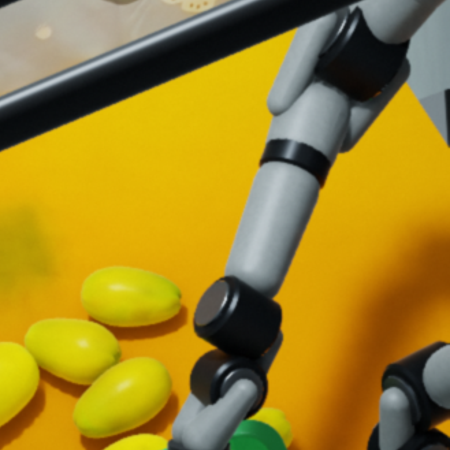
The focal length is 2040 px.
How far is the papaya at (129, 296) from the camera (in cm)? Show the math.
True size ≈ 10.6 cm
Endpoints: (80, 296), (181, 296)
Size in the image = 181 − 80 = 101 px
Distance from the camera = focal length × true size ÷ size in the image = 2040 × 10.6 ÷ 101 = 214.1 cm
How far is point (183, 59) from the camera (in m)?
0.78
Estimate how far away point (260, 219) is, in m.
1.85
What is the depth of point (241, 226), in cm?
186.1
